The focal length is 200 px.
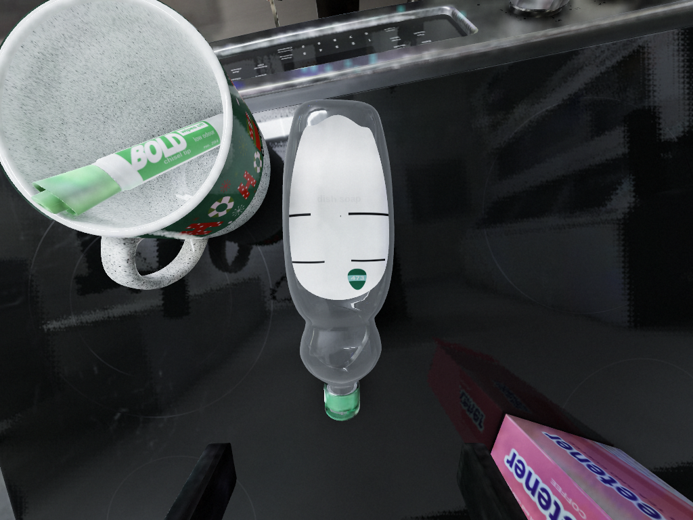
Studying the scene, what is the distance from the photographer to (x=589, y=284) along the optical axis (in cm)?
19.9

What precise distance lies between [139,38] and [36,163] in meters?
0.09

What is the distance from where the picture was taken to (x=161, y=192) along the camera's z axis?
17.5 cm

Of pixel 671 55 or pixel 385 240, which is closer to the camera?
pixel 385 240

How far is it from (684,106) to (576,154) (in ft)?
0.36

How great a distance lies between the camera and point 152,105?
15.6 cm

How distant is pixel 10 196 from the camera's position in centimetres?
19.1

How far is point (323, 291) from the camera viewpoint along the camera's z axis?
14.2 centimetres

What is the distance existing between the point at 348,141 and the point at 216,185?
0.09 metres

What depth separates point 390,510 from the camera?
0.681ft

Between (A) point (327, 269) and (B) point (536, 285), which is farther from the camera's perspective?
(B) point (536, 285)

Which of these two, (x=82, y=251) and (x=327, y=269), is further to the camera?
(x=82, y=251)

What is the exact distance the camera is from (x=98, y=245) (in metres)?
0.19

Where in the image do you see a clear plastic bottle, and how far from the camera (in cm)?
(320, 212), 14.0 cm

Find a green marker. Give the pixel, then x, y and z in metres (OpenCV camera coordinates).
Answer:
(179, 142), at (-0.111, -0.078, 0.135)

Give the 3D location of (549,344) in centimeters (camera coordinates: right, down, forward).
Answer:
(20.1, 8.4, 20.2)

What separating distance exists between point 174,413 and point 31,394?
13.9 cm

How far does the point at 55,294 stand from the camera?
19.5 centimetres

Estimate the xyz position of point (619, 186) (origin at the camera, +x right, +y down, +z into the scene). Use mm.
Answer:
(261, -70, 196)
